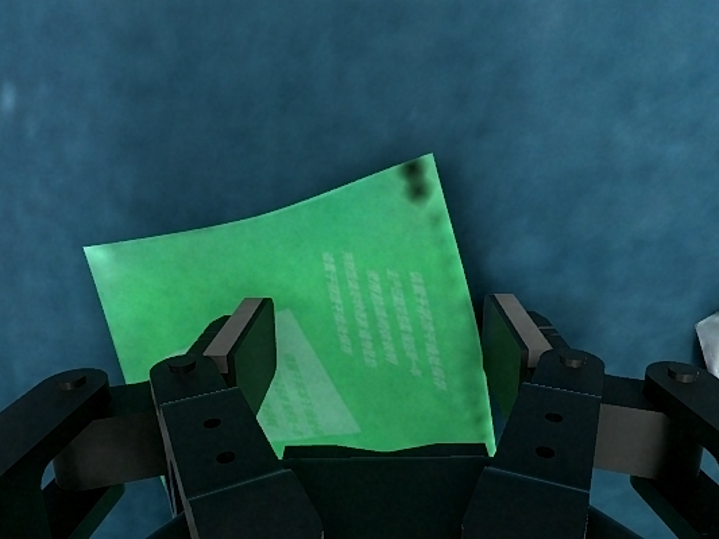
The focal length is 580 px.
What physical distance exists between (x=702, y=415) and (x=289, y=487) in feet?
0.223

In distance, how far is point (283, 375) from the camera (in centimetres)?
16.0

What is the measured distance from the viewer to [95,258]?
15.5 centimetres

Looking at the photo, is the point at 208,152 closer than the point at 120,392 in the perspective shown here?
No

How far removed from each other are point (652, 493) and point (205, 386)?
84 mm

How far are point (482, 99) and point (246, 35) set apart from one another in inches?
2.33

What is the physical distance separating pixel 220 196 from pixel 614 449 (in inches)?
4.26

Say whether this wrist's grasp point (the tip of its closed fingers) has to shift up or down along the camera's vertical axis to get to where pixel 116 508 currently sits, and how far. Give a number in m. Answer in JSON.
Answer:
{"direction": "down", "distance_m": 0.057}

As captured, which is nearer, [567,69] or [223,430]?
[223,430]

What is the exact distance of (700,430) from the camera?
9.1cm

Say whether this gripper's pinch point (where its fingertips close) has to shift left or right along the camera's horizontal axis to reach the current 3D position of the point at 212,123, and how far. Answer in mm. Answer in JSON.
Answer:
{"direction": "left", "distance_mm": 42}

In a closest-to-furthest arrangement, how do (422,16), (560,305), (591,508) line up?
(591,508) → (422,16) → (560,305)

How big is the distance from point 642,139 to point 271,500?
5.08 inches

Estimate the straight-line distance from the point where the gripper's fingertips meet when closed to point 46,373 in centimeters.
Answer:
9.6

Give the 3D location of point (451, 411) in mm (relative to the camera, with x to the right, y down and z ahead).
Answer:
(26, 40, 161)

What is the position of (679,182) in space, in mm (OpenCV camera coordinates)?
(83, -23, 148)

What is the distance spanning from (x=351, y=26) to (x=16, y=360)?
0.425ft

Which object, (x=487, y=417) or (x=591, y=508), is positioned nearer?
(x=591, y=508)

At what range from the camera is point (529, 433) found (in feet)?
0.260

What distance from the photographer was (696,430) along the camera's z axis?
0.303 ft

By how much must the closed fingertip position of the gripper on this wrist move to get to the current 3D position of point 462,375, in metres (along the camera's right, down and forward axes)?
(0.023, 0.012, 0.003)

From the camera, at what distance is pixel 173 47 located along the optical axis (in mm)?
140

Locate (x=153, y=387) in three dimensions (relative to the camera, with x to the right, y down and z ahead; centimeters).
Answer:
(-3.7, 2.1, 10.4)

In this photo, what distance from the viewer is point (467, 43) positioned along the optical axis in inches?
5.46

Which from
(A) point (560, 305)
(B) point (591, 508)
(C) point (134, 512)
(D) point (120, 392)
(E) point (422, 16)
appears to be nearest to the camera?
(B) point (591, 508)

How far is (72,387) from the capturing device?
0.341 feet

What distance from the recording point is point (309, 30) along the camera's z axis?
0.138 metres
